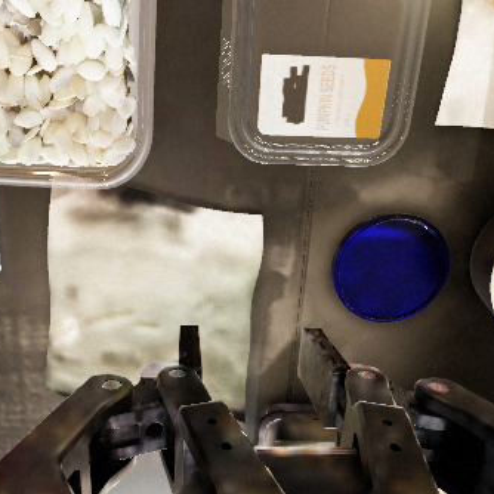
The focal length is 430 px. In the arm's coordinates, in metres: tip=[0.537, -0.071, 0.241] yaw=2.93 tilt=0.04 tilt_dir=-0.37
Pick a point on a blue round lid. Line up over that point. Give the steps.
Blue round lid: at (388, 253)
Where the gripper would land: (224, 253)
Offset right in the picture ≈ 0.126 m
Offset up in the picture ≈ 0.006 m
Picture right, in the arm's axes = (cos(yaw), sin(yaw)) = (cos(2.93), sin(2.93)) = (-0.978, 0.210)
Picture up, in the arm's axes = (-sin(yaw), cos(yaw)) = (-0.210, -0.978)
Move = offset right × picture right + offset up × picture up = 0.126 × (-0.978, 0.210) + 0.006 × (-0.210, -0.978) = (-0.124, 0.021) m
Goal = tip + move = (0.537, -0.071) + (-0.124, 0.021) = (0.413, -0.050) m
Length of the move = √((-0.124)² + 0.021²) = 0.126 m
Lined up already (within 0.02 m)? 0.126 ≥ 0.02, so no
